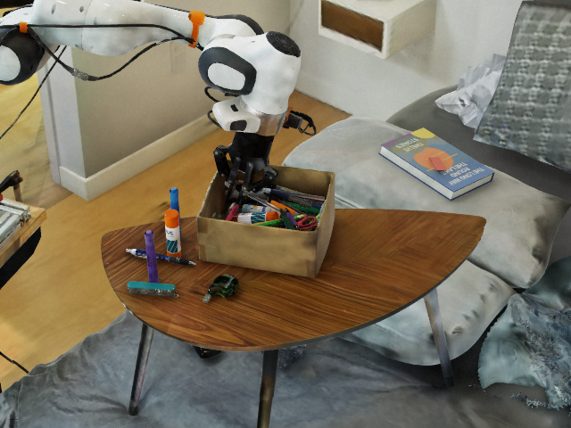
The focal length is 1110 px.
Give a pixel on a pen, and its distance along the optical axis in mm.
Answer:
(313, 204), 2193 mm

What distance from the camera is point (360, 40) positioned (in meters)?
3.896

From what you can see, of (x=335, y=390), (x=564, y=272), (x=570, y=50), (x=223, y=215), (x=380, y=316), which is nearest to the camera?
(x=380, y=316)

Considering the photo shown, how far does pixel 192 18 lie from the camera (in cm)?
207.1

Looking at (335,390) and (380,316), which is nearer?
(380,316)

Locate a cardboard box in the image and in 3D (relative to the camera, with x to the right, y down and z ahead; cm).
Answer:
[292,244], at (1.2, 5.7, 205.8)

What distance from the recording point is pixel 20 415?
8.174 feet

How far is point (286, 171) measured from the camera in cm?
220.8

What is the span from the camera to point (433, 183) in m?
2.710

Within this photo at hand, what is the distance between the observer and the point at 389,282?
6.856ft

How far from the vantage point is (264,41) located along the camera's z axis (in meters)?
1.961

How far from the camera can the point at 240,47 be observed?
1.972 metres

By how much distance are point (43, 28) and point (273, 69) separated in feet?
1.396

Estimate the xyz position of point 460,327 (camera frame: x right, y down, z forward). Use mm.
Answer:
(383, 249, 2423)

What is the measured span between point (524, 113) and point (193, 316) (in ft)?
4.877

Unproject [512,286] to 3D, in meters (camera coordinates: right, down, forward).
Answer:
(0.543, 0.174, 2.649)

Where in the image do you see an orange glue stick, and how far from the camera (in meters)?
(174,239), 2.105 meters

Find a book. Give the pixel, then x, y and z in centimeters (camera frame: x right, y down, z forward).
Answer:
(414,151), at (32.5, -15.9, 279.3)

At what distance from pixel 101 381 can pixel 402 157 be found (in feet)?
2.991

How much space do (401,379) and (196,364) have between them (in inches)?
18.73

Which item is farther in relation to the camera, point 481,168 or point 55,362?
point 481,168
